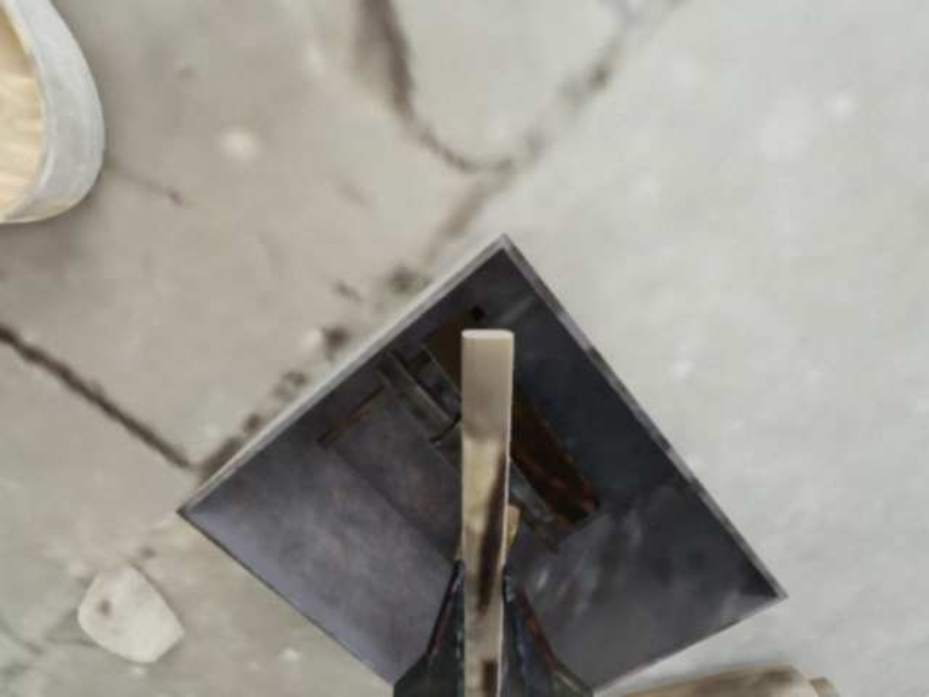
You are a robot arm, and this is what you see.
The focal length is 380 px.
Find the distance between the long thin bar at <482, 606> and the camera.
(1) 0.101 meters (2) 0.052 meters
(1) 0.101 meters
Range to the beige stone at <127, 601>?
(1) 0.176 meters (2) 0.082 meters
(1) 0.176 meters
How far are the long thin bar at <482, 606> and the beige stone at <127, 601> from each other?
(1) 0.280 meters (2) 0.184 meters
(2) 0.184 meters
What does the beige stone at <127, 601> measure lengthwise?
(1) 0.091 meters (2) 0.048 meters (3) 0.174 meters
(2) 0.048 meters
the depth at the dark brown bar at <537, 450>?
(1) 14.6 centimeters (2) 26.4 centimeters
(1) 14.6 centimeters
